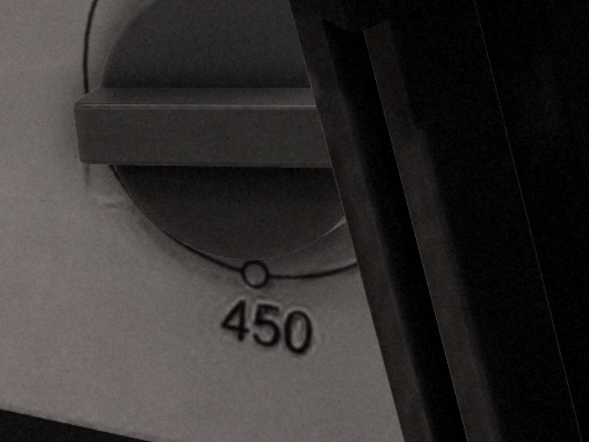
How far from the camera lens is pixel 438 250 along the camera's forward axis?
1.074 feet

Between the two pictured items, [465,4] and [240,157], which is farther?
[240,157]

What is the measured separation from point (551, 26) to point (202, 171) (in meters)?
0.245

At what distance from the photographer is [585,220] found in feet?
1.102

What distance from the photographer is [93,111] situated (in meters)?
0.561

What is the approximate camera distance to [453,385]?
13.66 inches

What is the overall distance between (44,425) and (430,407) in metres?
0.575

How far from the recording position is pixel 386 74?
0.322 metres

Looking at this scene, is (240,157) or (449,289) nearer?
(449,289)

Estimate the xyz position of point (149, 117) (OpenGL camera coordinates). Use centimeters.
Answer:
(-1.9, 1.3, -55.8)

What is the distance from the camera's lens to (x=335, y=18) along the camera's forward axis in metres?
0.314

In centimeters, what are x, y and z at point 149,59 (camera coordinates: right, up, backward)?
(-1.9, 2.1, -56.6)

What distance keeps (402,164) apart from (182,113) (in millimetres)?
231

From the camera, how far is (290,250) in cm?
56.6

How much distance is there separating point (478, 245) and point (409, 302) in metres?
0.016

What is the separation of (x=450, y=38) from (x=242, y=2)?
9.50 inches

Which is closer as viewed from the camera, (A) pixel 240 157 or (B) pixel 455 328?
(B) pixel 455 328

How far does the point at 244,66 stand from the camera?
561 mm

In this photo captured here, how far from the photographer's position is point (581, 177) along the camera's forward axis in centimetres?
33.4

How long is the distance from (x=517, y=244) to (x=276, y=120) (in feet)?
0.741

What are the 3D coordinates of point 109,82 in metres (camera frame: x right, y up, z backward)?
(-0.024, 0.018, -0.569)
